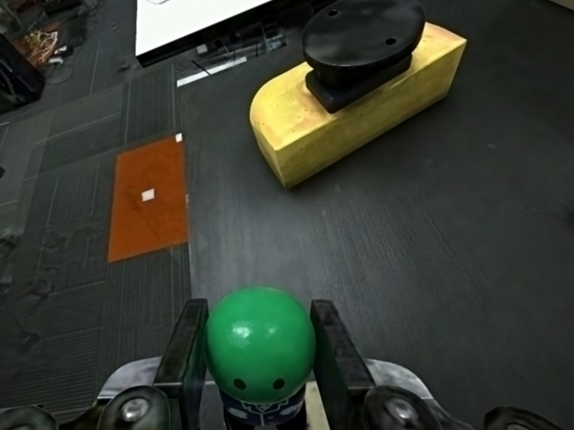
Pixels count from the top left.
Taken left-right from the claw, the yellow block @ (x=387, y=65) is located 7 cm to the right.
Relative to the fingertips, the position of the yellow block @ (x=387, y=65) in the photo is higher.
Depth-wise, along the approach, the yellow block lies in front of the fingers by 9 cm.
